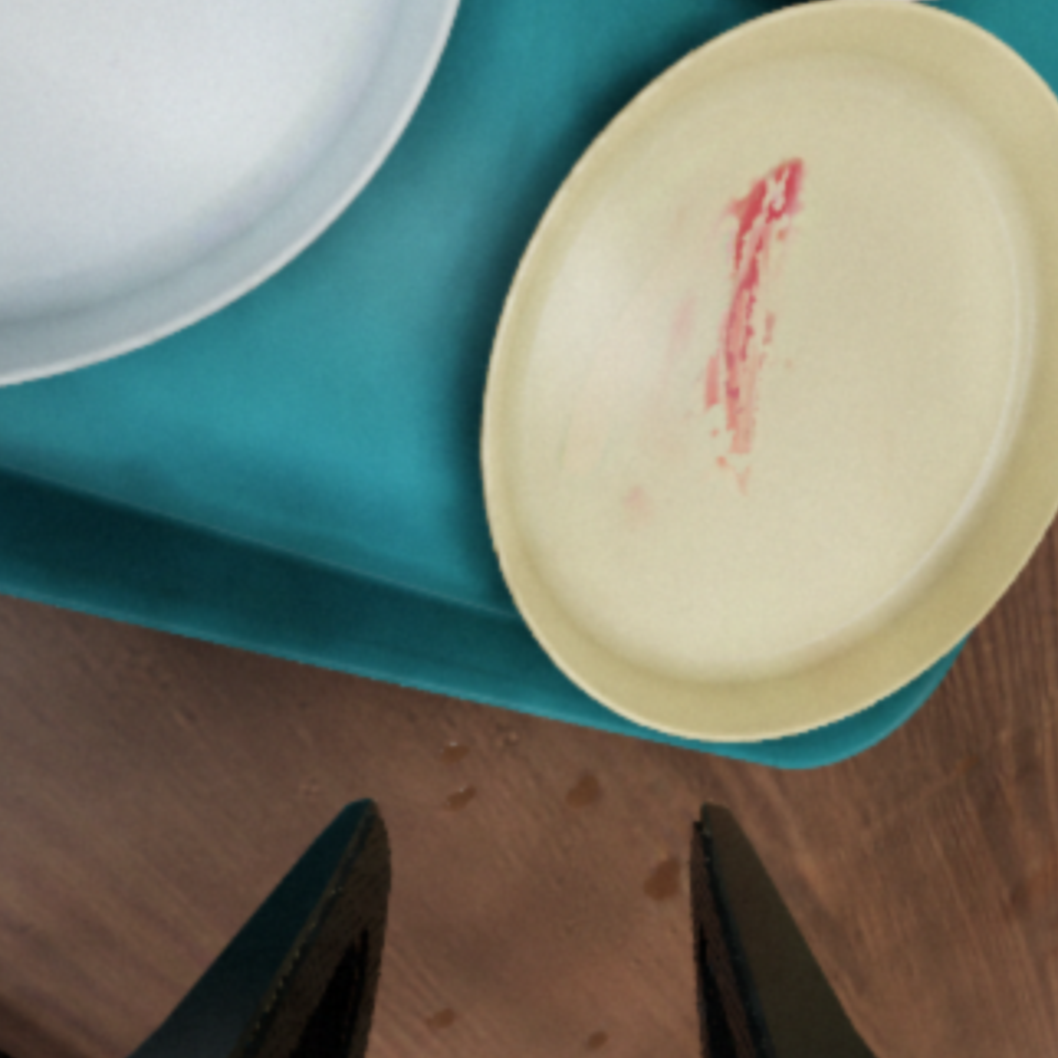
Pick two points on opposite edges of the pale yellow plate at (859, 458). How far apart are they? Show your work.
Real size ≈ 18.4 cm
Edge pixels: (623, 716), (970, 23)
Size in pixels = √((970 - 623)² + (716 - 23)²) = 775 px
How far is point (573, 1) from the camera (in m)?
0.154
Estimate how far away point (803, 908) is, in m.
0.281
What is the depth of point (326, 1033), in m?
0.085
